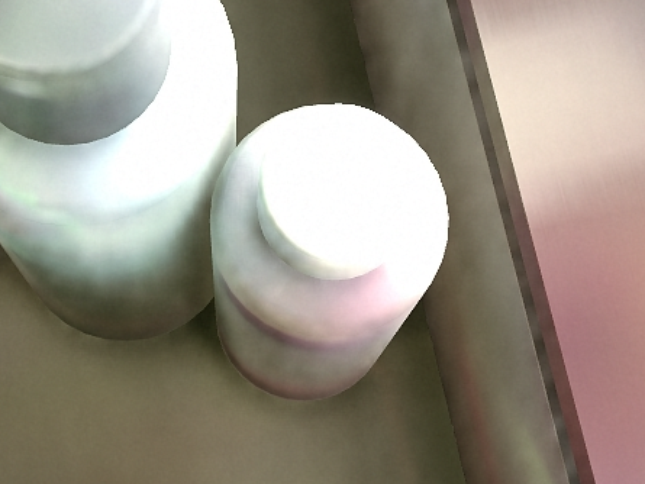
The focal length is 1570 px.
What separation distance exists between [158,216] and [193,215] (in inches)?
0.87

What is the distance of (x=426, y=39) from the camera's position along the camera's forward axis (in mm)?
404

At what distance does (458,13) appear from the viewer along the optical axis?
37.1 centimetres

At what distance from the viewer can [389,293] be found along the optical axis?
322 millimetres

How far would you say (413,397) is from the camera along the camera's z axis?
0.46 meters

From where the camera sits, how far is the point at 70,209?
0.971ft

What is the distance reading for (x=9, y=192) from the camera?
294 millimetres

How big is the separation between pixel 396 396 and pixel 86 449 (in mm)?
92

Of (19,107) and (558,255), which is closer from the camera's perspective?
(19,107)

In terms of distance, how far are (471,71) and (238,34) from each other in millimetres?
130

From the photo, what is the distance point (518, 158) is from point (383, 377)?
12.9cm

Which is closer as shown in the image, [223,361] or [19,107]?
[19,107]

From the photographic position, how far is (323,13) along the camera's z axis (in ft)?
1.59

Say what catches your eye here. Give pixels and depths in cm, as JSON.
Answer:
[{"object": "small white bottle", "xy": [325, 207], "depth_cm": 29.8}]

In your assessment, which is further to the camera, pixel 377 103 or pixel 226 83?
pixel 377 103

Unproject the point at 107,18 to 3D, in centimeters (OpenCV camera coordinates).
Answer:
(-3.4, -3.6, 25.2)

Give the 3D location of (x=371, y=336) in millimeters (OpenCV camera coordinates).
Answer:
(11, 21, 342)

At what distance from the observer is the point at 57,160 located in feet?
0.96
